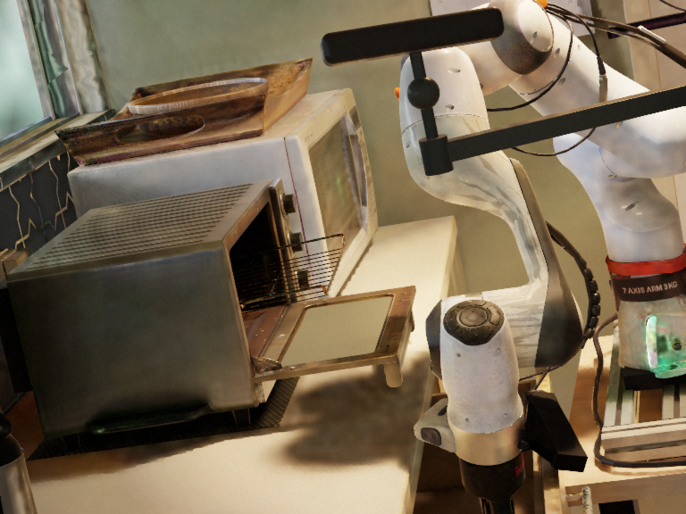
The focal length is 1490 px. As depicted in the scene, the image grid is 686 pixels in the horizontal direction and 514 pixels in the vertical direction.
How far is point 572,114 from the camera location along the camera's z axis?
1437 millimetres

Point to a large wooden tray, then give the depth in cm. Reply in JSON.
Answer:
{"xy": [121, 144], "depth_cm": 243.2}

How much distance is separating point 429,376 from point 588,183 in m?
0.373

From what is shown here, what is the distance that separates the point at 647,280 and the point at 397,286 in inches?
20.88

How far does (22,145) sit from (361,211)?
0.625 metres

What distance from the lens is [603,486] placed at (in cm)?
196.6

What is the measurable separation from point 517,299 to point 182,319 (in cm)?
45.1

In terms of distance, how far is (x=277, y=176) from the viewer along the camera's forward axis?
2.373 metres

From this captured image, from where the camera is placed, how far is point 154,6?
2.970 meters

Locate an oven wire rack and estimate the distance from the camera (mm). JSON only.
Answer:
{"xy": [338, 262], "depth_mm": 2100}

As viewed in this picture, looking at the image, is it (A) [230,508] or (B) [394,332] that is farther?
(B) [394,332]

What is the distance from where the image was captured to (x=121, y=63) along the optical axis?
9.867ft

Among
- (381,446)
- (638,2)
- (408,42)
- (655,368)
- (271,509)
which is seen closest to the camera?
(408,42)

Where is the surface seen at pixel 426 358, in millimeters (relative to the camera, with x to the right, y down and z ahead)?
(119, 144, 2116)

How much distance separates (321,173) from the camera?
2.460 meters

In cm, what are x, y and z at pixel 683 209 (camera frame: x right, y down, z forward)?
(67.9, -9.5, 296.6)

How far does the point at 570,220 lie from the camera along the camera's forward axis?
2983 mm

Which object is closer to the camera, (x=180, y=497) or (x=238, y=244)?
(x=180, y=497)

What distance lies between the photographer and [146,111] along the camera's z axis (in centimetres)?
254.9
